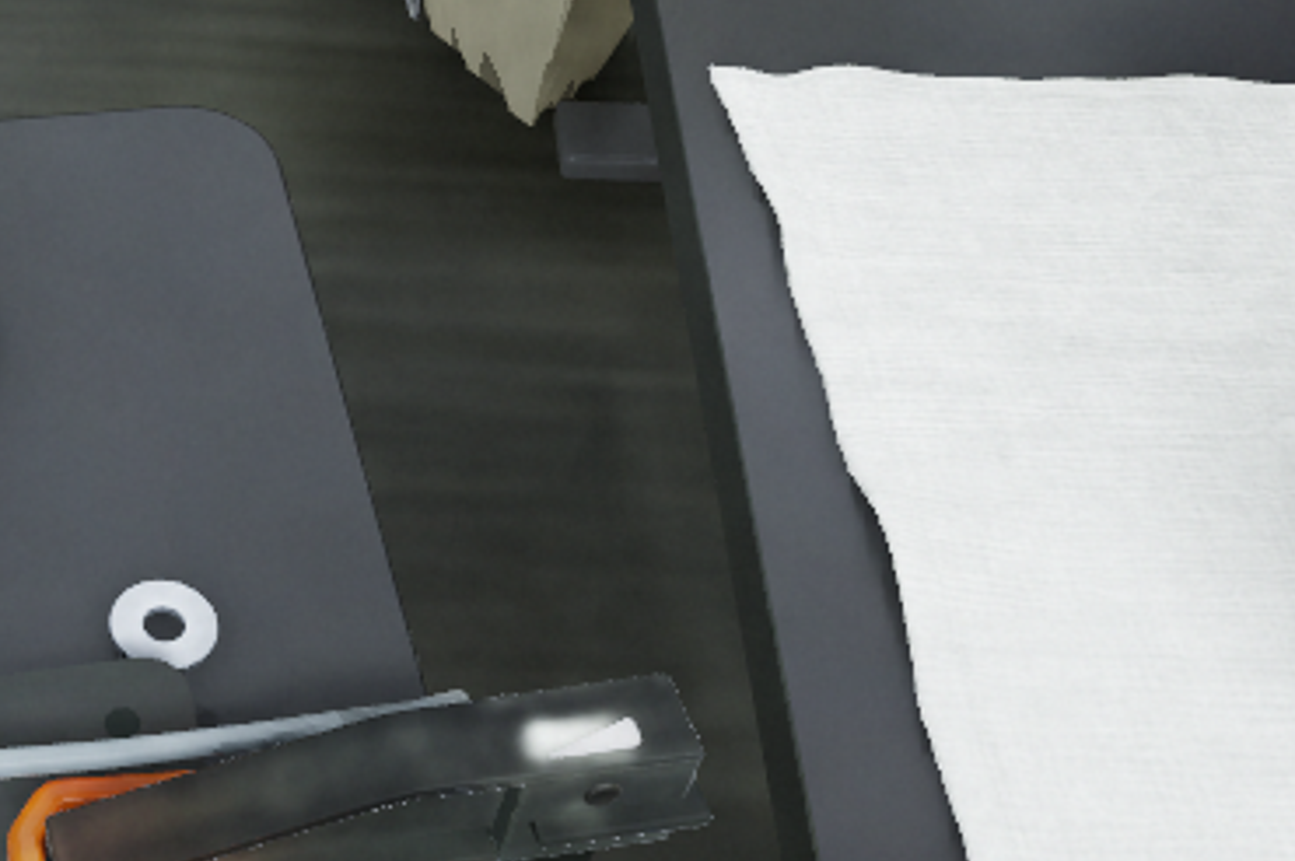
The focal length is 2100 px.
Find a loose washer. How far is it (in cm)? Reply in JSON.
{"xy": [159, 596], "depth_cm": 38.8}
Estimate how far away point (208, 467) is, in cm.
41.3
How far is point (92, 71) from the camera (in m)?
1.683
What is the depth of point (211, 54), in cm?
170.8
